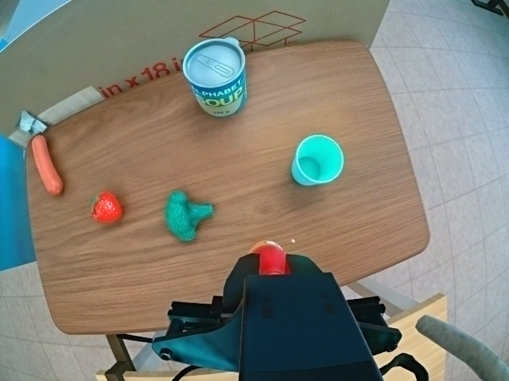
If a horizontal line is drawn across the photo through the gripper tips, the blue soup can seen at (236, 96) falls above it.
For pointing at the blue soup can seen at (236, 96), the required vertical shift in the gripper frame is up.
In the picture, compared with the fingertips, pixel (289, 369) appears lower.
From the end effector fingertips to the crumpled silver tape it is 17 in.
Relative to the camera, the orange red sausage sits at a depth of 11 in.
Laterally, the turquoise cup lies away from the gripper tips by 3 in to the right.
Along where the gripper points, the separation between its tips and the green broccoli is 5 in.
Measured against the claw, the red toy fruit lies left.
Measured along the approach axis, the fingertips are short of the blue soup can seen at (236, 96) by 6 in.
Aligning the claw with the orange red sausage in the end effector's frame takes 12 in to the left and 1 in up.
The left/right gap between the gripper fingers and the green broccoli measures 4 in to the left.
